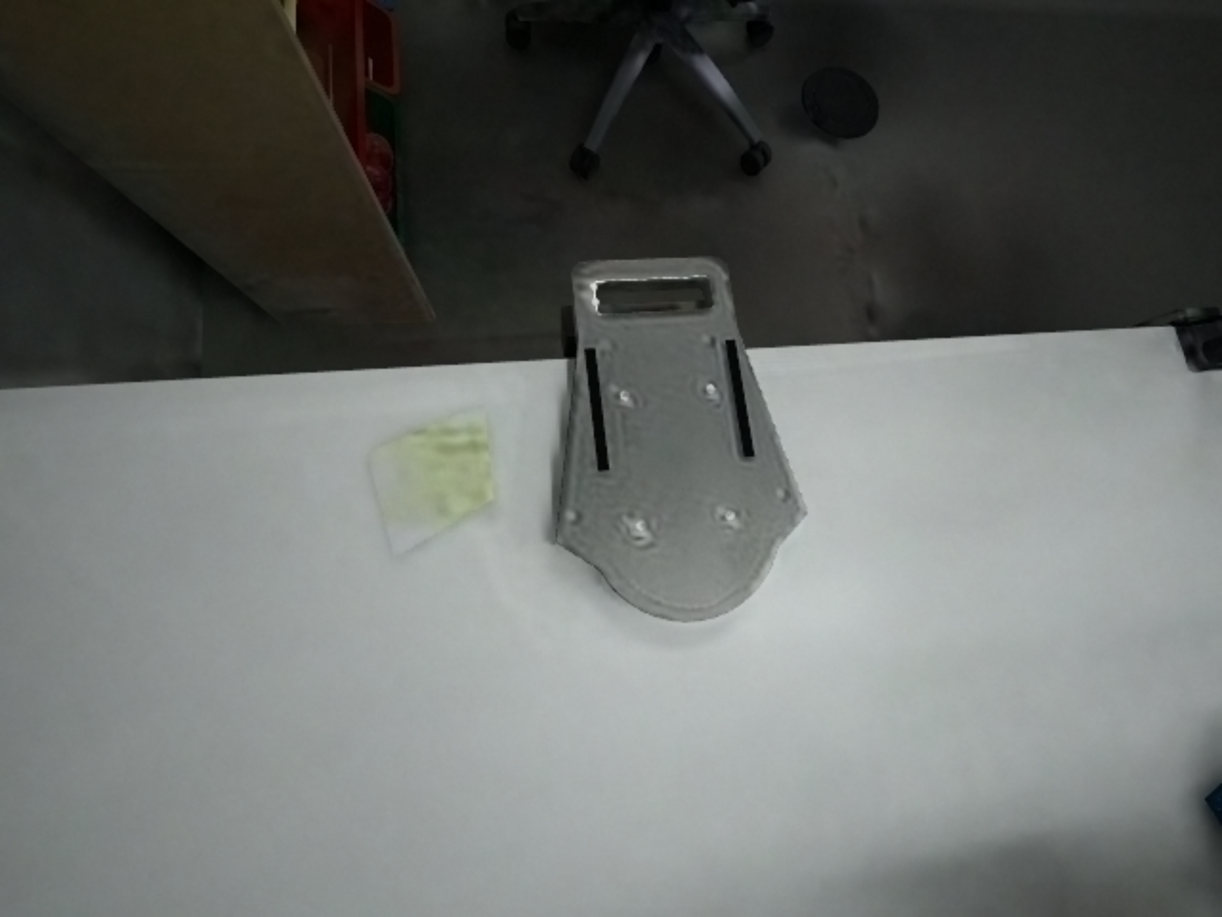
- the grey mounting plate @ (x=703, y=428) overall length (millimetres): 281
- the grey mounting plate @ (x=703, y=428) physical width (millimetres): 165
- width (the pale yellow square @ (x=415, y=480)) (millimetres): 84
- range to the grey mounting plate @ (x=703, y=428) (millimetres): 374
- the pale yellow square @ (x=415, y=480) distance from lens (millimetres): 357
